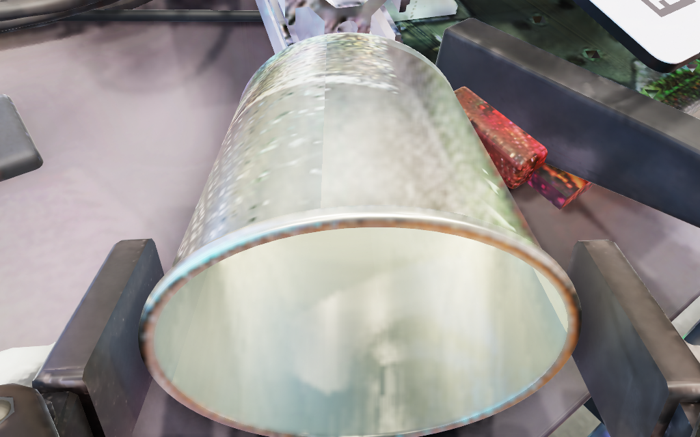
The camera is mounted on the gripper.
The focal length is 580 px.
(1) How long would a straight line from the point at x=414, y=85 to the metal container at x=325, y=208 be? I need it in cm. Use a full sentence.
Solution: The 3D distance between the point at x=414, y=85 and the metal container at x=325, y=208 comes to 4.7 cm.
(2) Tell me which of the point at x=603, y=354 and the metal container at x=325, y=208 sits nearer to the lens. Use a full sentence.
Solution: Of the point at x=603, y=354 and the metal container at x=325, y=208, the camera is closer to the metal container at x=325, y=208.
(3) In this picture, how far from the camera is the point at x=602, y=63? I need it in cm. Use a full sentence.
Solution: The scene depth at the point at x=602, y=63 is 20.5 cm.
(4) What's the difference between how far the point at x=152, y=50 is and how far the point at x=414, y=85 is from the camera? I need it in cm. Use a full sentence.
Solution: The point at x=152, y=50 is more remote from the camera than the point at x=414, y=85 by 8.8 cm.
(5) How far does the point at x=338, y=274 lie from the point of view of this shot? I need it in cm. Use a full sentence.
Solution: From the lens, the point at x=338, y=274 is about 14.8 cm away.
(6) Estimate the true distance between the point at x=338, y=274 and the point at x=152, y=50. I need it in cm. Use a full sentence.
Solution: The distance separating the point at x=338, y=274 and the point at x=152, y=50 is roughly 11.0 cm.
